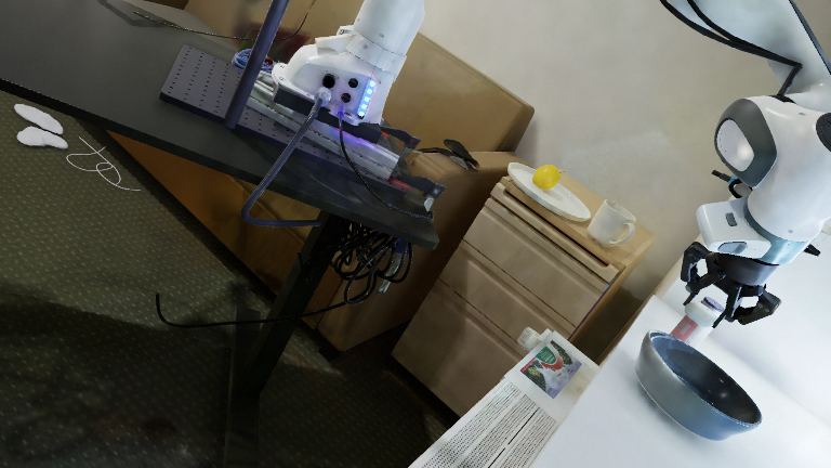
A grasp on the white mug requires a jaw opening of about 0.11 metres.
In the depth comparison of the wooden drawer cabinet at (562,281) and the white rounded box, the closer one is the white rounded box.
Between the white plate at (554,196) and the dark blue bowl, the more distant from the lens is the white plate.
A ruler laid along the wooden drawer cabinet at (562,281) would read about 0.38 metres.
